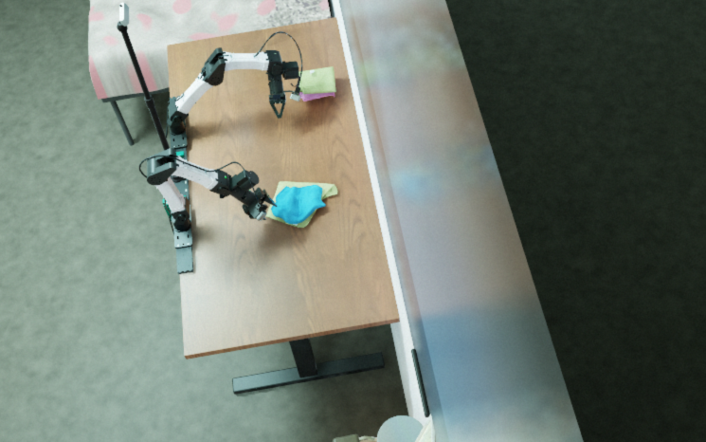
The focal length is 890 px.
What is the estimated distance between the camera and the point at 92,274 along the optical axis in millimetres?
4355

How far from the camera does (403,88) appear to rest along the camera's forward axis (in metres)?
1.885

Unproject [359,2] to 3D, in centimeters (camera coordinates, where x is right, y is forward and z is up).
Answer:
(2.0, 268.2, 65.7)

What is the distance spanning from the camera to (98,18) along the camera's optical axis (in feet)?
14.343

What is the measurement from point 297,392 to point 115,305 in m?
1.002

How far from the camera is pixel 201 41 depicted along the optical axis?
4.141 metres

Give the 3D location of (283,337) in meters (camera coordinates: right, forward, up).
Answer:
(-0.253, 3.267, -0.425)

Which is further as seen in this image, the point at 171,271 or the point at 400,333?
the point at 171,271

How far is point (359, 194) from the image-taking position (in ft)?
11.791

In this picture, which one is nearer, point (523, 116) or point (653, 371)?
point (653, 371)

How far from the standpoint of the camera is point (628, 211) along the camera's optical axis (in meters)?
4.329

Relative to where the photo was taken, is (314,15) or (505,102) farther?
(505,102)

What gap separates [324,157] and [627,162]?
1694 millimetres

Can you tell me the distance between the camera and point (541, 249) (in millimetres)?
4247

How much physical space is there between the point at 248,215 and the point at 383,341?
92.1 cm

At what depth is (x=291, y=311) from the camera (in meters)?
3.323

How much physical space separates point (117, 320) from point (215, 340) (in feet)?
3.625
